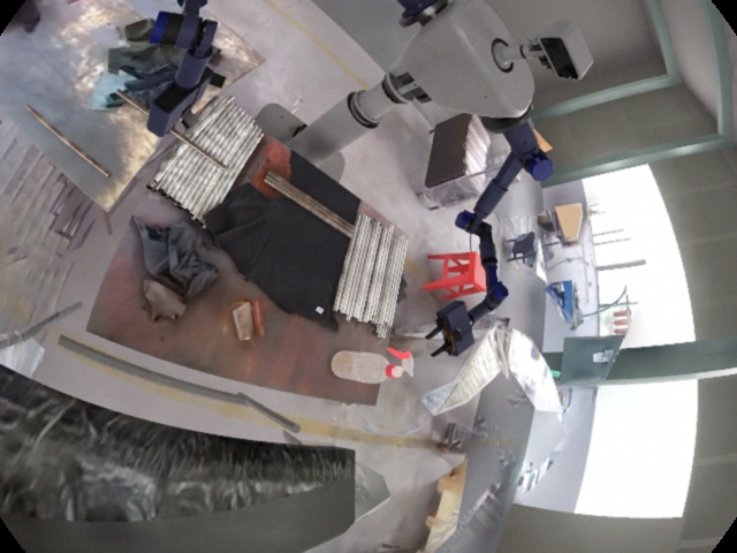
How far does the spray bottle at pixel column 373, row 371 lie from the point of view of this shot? That's 77.4 cm.
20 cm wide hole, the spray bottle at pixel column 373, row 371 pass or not yep
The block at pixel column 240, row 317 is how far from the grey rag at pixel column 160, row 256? It comes to 24.8 cm.
